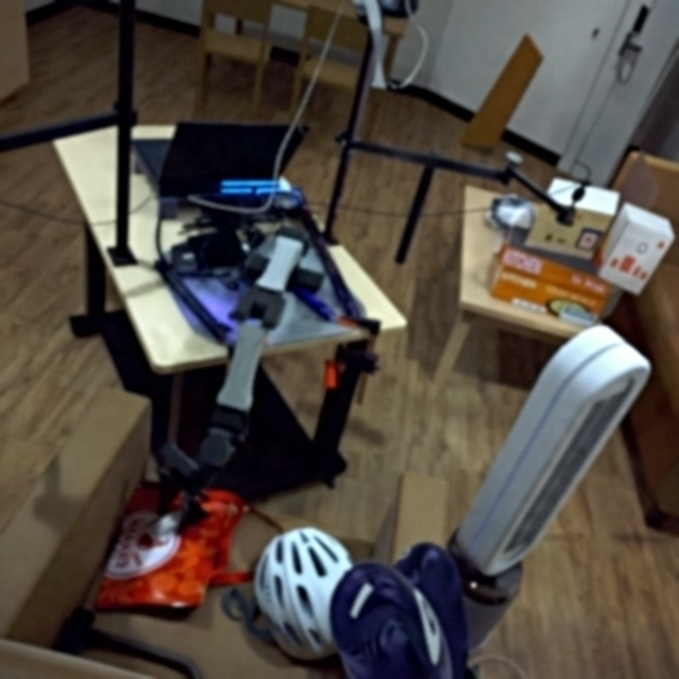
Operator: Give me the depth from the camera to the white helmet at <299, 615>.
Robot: 1.25 m or so.
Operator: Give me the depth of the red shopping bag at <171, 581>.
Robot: 1.31 m or so.
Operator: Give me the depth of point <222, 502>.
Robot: 1.49 m or so.
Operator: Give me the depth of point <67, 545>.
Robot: 1.14 m or so.
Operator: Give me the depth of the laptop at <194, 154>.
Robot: 1.74 m or so.
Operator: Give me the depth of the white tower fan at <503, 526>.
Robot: 1.53 m or so.
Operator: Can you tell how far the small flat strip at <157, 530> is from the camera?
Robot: The small flat strip at <157, 530> sits about 1.40 m away.
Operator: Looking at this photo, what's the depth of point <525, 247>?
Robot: It's 2.58 m away.
